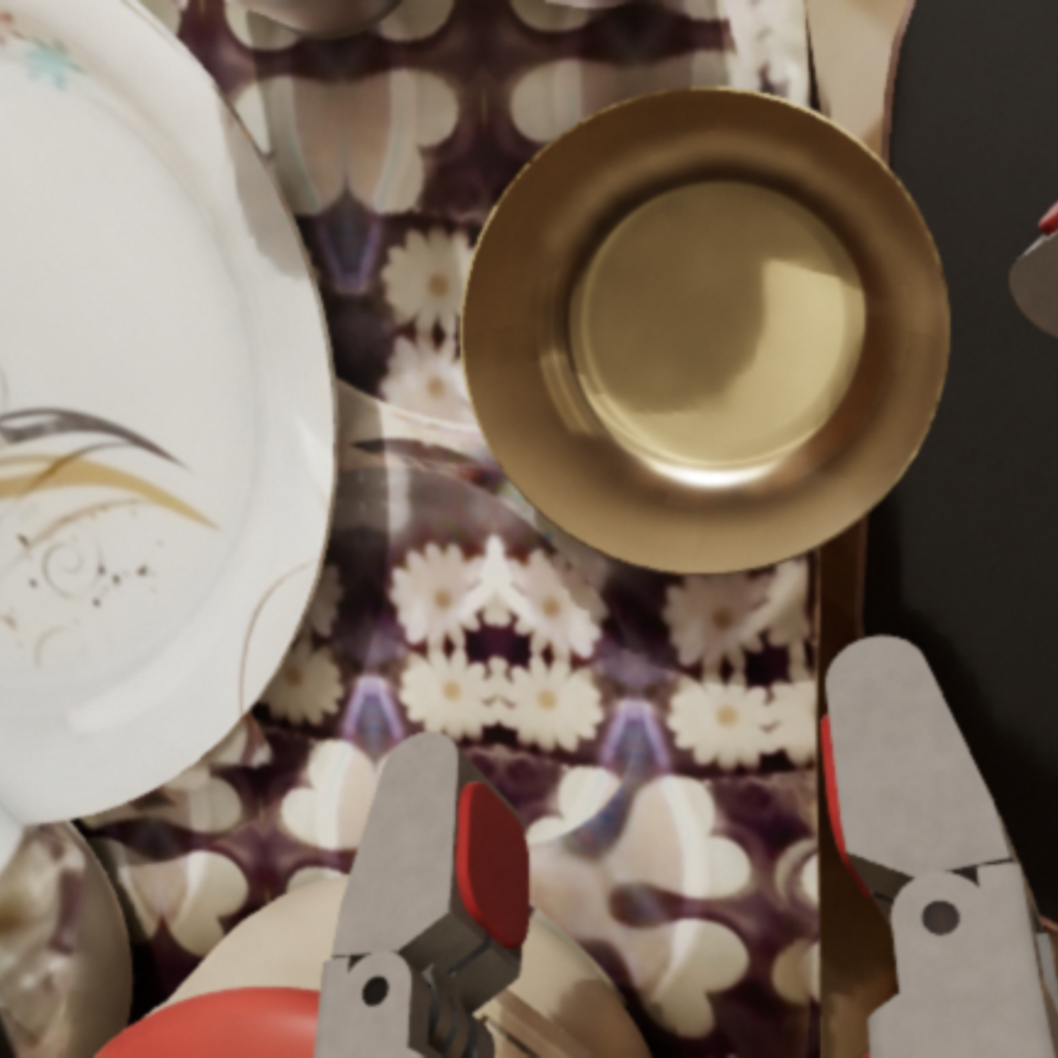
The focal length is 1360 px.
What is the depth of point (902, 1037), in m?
0.21
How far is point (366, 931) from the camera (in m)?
0.28
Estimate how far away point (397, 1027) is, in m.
0.26
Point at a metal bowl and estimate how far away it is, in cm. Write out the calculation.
Position in the image: (745, 424)
Edges: (460, 330), (949, 330)
Apparent span = 949 - 460 = 489 px
Physical span ≈ 12.6 cm
Depth = focal length · physical span / apparent span = 1360 · 12.6 / 489 = 35.0 cm
